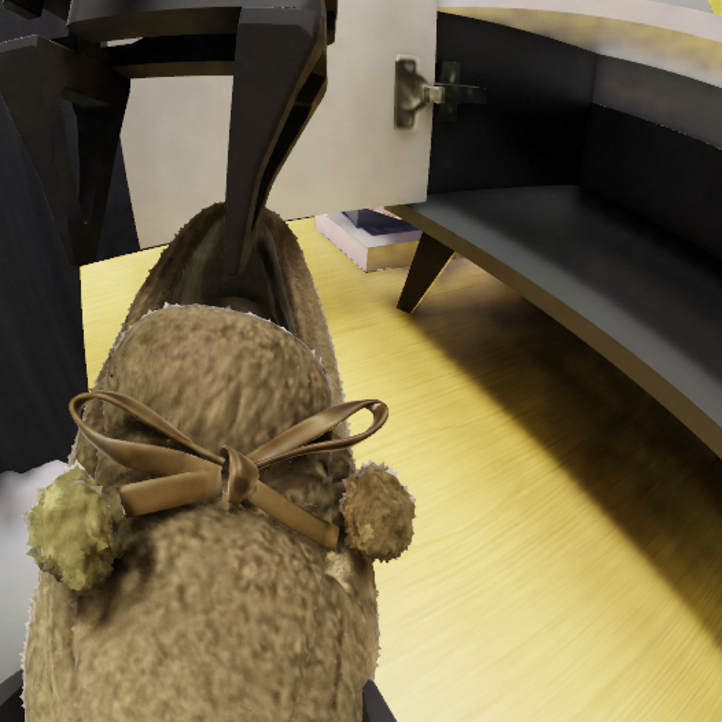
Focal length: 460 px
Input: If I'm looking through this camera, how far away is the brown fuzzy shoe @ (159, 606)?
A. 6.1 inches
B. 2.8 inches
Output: B
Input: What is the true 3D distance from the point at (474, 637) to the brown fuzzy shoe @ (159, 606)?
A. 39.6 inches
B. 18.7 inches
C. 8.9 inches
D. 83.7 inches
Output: C
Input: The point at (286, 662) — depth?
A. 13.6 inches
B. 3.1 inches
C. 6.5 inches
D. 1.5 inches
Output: B
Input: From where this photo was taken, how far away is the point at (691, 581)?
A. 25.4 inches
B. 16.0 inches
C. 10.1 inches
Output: C
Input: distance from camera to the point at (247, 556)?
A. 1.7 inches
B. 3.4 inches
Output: B
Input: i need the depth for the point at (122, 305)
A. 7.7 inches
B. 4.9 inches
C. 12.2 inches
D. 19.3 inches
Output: D
